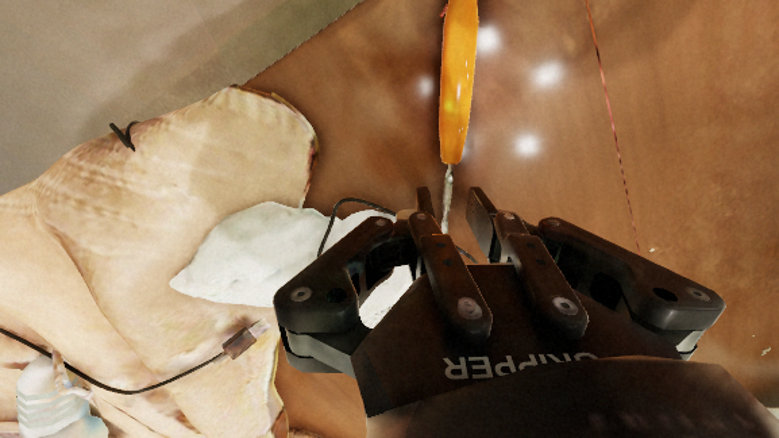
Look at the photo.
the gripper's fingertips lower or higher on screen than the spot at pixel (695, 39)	Lower.
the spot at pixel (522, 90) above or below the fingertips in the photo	Above.
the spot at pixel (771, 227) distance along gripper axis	0.9 cm.
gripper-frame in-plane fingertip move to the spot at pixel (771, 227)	Right 24.1 cm, down 2.9 cm.
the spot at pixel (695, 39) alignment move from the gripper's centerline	Right 12.9 cm, up 8.8 cm.
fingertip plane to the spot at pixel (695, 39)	1.0 cm.
